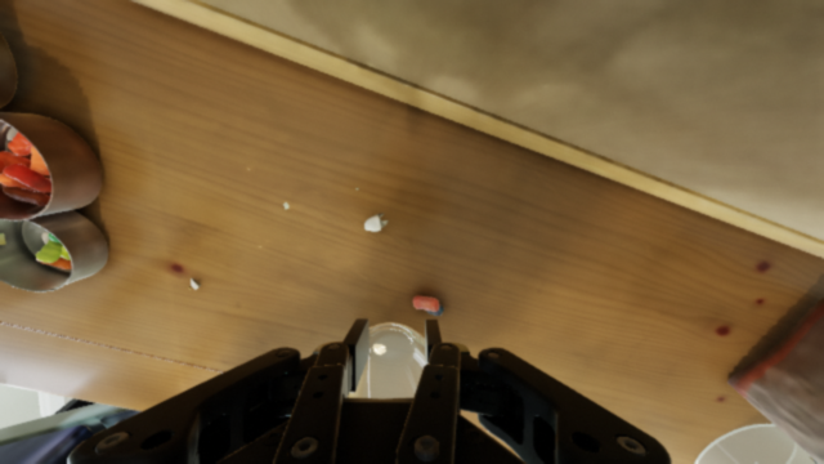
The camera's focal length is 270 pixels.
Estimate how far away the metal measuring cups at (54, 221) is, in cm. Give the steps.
Actual span ~ 13.3 cm
Opposite edges: (54, 120), (54, 290)
Span in pixels = 290 - 120 = 170 px
Distance = focal length * actual span / span in pixels = 270 * 13.3 / 170 = 21.1 cm
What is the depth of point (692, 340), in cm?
28.5
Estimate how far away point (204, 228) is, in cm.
22.7
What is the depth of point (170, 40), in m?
0.184
